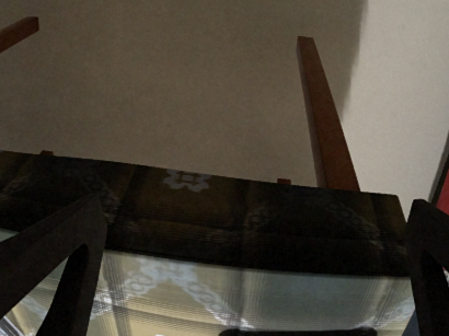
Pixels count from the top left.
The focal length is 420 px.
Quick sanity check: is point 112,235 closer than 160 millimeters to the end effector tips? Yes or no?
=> no
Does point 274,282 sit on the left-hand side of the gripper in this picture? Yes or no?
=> no
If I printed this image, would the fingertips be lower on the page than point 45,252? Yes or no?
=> No.
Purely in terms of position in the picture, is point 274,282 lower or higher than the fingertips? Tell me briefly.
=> Point 274,282 is lower in the picture.
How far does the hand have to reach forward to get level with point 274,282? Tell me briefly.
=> Around 145 millimeters forward.
